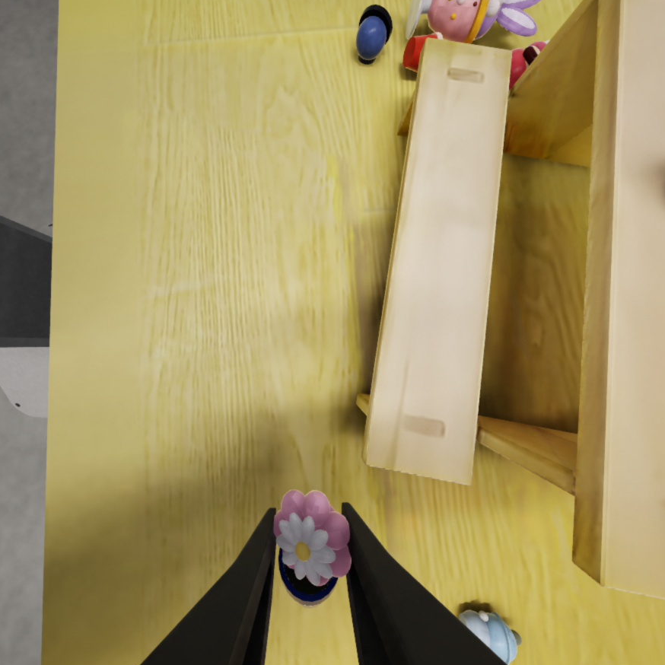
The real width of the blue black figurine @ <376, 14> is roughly 2.9 centimetres.
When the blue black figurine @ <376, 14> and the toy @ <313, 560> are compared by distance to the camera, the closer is the toy.
